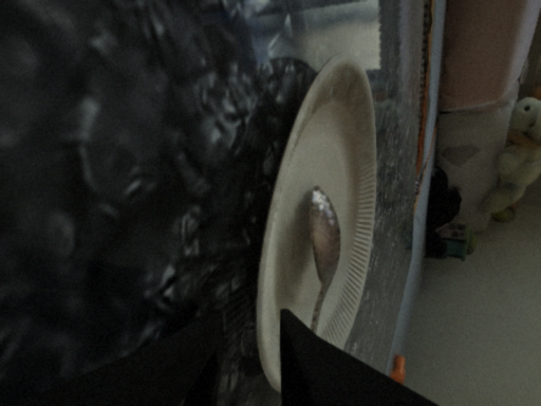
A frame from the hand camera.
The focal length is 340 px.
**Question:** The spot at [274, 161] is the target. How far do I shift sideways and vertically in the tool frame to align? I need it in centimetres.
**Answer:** Go 0.8 centimetres right and 5.1 centimetres up.

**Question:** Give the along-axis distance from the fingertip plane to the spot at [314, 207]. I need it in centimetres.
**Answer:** 5.9 centimetres.

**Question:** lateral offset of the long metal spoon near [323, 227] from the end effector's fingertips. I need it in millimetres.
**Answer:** Roughly 33 millimetres right.

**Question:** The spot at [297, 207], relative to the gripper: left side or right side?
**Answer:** I'd say right.

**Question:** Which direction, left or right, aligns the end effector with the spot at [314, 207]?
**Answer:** That's right.

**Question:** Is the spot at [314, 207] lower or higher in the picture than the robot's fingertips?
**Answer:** In the picture, the spot at [314, 207] appears higher than the robot's fingertips.

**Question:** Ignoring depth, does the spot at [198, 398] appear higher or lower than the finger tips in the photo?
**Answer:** In the photo, the spot at [198, 398] appears lower than the finger tips.

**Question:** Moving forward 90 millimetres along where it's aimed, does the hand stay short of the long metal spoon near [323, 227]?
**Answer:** no

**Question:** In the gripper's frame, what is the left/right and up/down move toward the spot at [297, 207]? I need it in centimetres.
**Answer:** The gripper should go 2.0 centimetres right and 2.5 centimetres up.

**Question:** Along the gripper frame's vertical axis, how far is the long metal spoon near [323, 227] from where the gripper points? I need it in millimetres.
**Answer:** Move the gripper 16 millimetres up.

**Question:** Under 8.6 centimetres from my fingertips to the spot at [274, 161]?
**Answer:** yes

